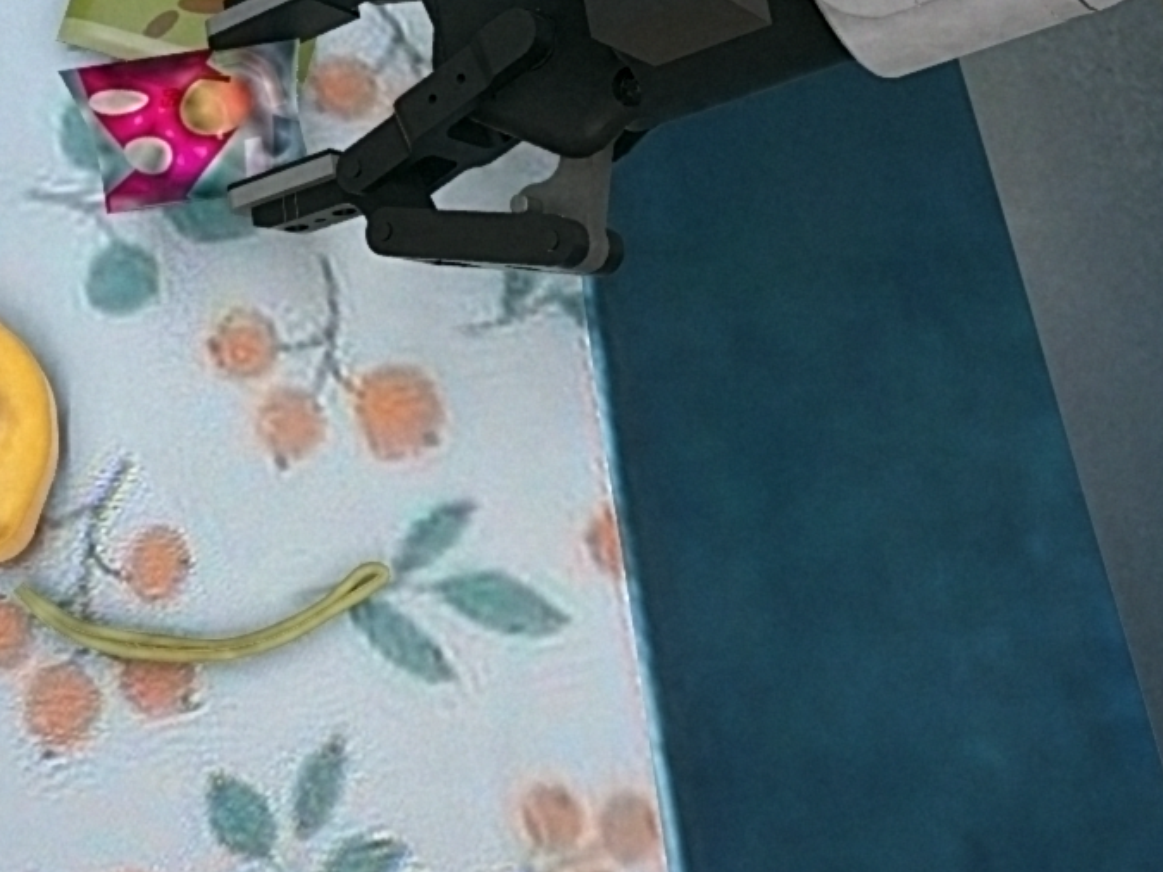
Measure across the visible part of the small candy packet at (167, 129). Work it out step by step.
True span ~ 5.4 cm
Endpoints: (93, 140), (297, 111)
Apparent span = sqrt((297 - 93)**2 + (140 - 111)**2) = 206 px
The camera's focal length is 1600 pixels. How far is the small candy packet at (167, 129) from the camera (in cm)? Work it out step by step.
Distance = focal length * true span / apparent span = 1600 * 5.4 / 206 = 41.9 cm
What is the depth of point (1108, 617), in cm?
52.3
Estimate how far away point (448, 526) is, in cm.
48.8
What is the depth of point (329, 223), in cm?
41.9
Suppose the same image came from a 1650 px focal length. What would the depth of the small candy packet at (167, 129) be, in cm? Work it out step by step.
Distance = focal length * true span / apparent span = 1650 * 5.4 / 206 = 43.3 cm
